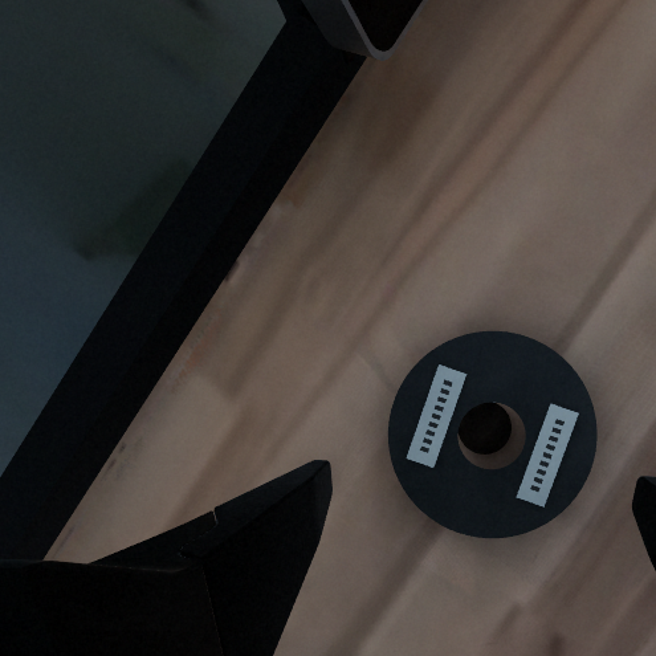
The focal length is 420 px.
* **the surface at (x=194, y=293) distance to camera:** 19.8 centimeters.
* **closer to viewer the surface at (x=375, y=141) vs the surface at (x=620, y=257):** The surface at (x=620, y=257).
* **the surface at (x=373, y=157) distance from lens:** 19.6 centimeters.
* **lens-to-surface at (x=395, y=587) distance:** 16.1 centimeters.
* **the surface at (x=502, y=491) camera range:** 12.3 centimeters.
